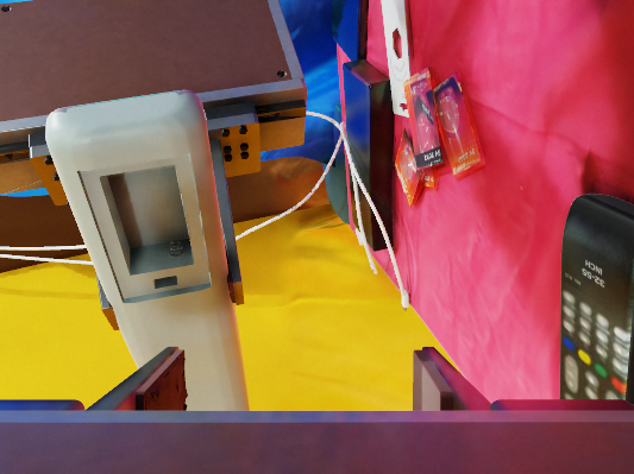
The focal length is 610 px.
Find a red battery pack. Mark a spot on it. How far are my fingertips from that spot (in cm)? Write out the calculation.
Where the fingertips would meet: at (300, 383), depth ≈ 18.5 cm
Red battery pack: at (456, 109), depth ≈ 39.2 cm
Forward = object depth − fingertip depth = 39.2 − 18.5 = 20.7 cm
Right of the fingertips ≈ 9.3 cm
Down from the fingertips ≈ -12.6 cm
Distance = √(forward² + right² + down²) = √(20.7² + 9.3² + (-12.6)²) = 26.0 cm
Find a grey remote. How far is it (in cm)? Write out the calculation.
Location: (155, 172)
Edge pixels: (95, 268), (224, 248)
Apparent size = √((224 − 95)² + (268 − 248)²) = 131 px
Real size ≈ 4.7 cm
Distance = focal length × real size / apparent size = 610 × 4.7 / 131 = 21.9 cm
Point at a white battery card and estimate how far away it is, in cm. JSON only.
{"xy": [390, 13], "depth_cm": 46.5}
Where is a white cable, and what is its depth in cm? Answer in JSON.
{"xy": [403, 292], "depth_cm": 56.6}
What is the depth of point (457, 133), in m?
0.40
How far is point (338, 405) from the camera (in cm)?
52.0
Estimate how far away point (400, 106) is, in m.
0.49
